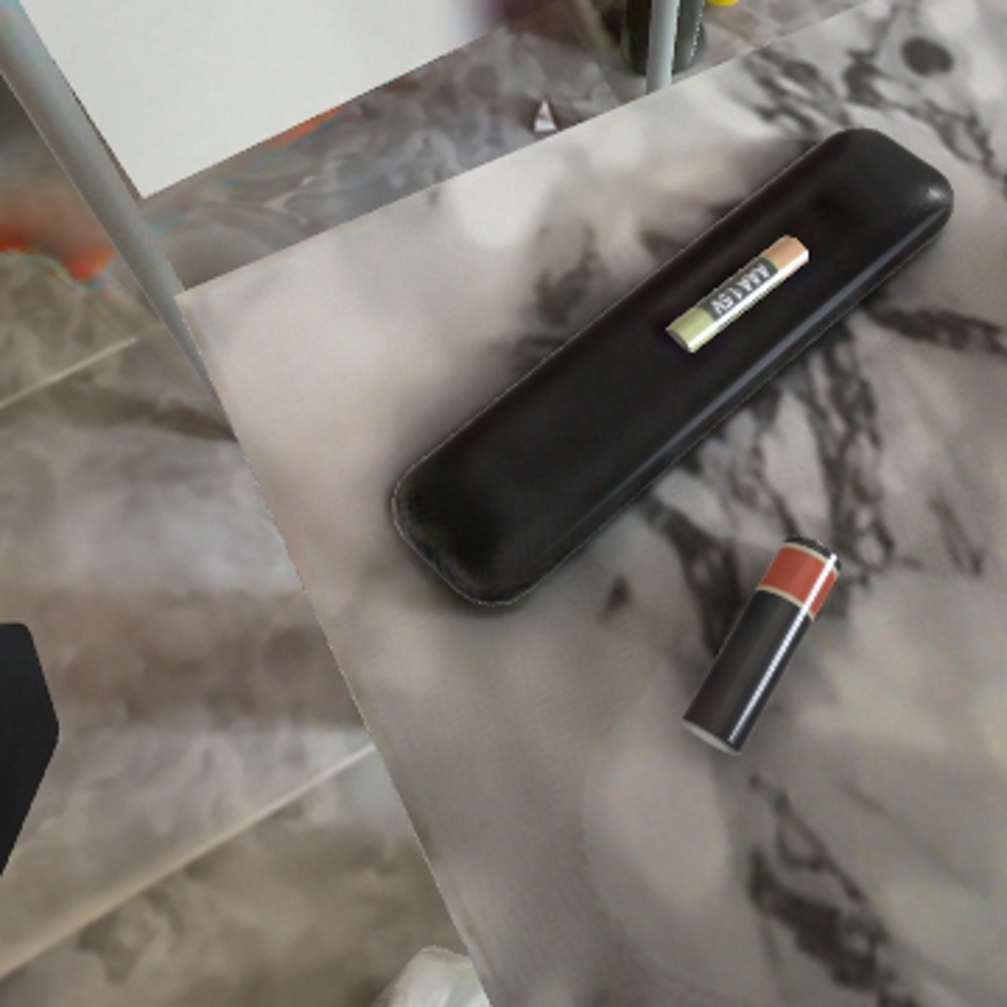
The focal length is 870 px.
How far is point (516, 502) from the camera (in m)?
0.20
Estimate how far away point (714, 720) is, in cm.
17.9
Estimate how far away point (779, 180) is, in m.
0.23
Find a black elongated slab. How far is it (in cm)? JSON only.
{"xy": [667, 337], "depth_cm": 21.0}
